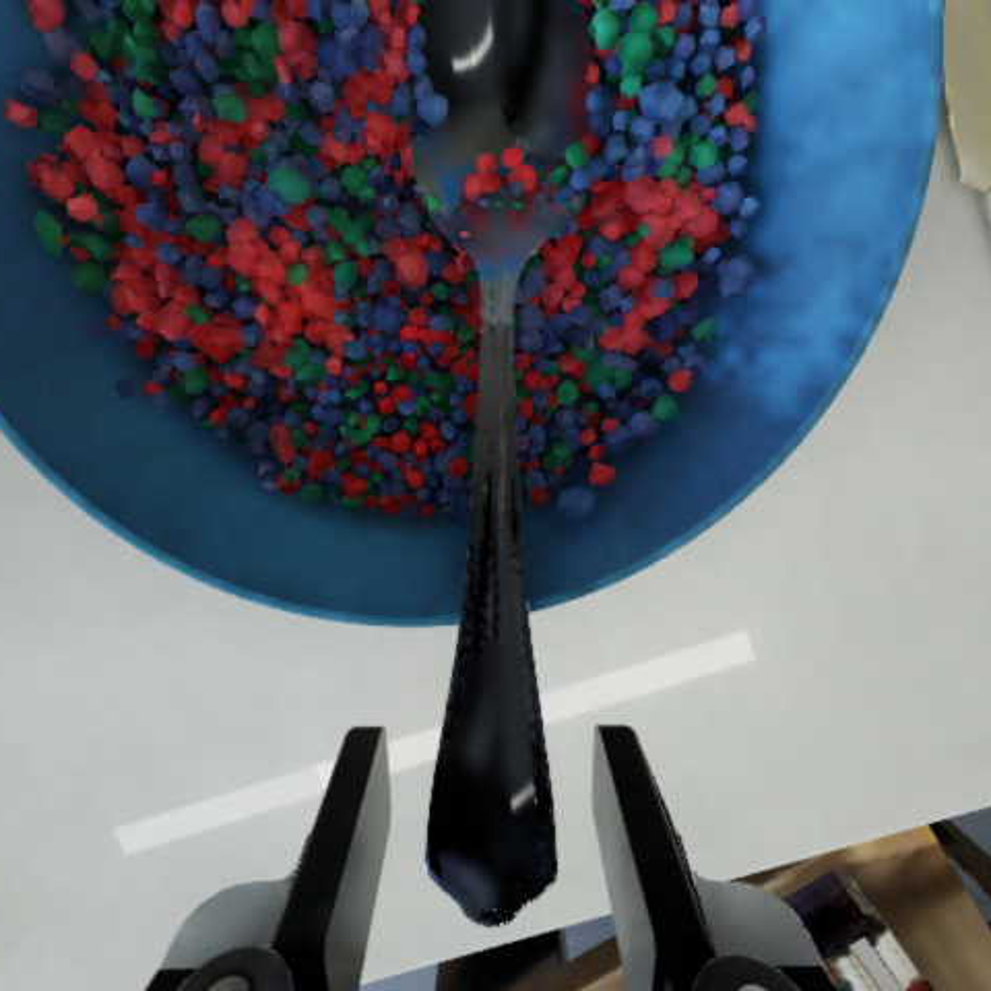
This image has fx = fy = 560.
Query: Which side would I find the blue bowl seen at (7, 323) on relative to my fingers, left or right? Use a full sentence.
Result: From the hand's current position, the blue bowl seen at (7, 323) is to the left.
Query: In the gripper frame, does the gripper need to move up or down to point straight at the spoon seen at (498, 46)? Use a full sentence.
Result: In the gripper's frame, pointing straight at the spoon seen at (498, 46) requires the gripper to move up.
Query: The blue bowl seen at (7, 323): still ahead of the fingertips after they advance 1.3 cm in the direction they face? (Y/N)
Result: Y
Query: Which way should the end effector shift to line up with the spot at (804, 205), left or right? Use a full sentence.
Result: From the hand's current position, the spot at (804, 205) is to the right.
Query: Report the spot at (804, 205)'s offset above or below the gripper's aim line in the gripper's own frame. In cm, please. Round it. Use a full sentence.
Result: The TCP, moving up or down in the end effector's frame to center on the spot at (804, 205), needs to go 10 cm up.
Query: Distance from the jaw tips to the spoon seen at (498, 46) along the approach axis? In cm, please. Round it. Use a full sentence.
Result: The forward distance from the fingertips along the tool axis to the spoon seen at (498, 46) is 7 cm.
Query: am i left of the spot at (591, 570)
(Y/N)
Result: Y
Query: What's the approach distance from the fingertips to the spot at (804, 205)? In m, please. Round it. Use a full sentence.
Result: Moving straight along its axis, the tool tip reaches the level of the spot at (804, 205) after 0.04 m.
